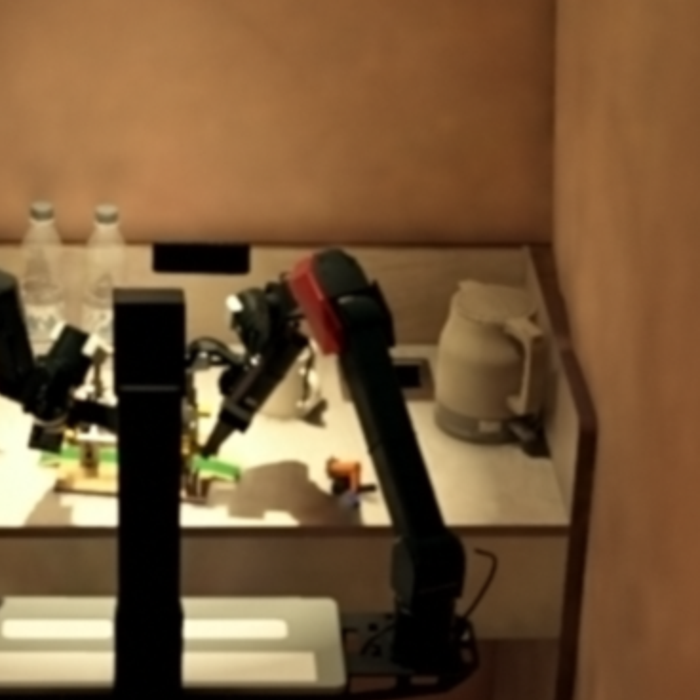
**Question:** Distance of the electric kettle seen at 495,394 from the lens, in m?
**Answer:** around 4.23 m

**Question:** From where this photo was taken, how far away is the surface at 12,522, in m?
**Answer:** around 4.01 m

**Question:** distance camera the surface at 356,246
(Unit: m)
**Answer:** around 4.47 m

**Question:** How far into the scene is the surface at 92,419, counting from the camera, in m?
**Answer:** around 3.93 m

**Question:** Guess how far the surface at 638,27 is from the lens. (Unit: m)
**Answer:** around 3.77 m

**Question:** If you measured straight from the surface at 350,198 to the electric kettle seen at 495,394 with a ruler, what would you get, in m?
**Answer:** around 0.40 m

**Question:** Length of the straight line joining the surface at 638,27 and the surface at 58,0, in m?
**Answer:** around 0.90 m

